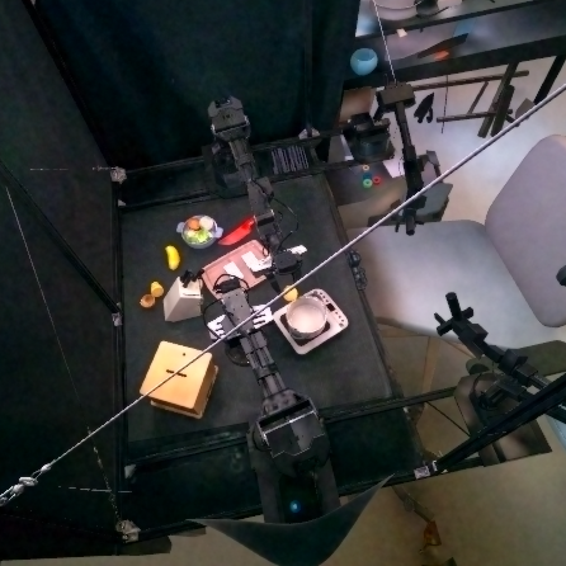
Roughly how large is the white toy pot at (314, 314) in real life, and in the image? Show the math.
Real size ≈ 12.3 cm
Edges: (301, 295), (312, 337)
Apparent size = sqrt((312 - 301)^2 + (337 - 295)^2) = 43 px
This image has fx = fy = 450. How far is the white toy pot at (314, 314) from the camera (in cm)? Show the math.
Depth = focal length * real size / apparent size = 450 * 12.3 / 43 = 128.7 cm
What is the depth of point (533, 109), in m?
0.149
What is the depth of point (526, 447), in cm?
104.6
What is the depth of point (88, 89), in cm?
141.8
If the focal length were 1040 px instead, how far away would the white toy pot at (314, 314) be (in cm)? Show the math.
Depth = focal length * real size / apparent size = 1040 * 12.3 / 43 = 297.5 cm
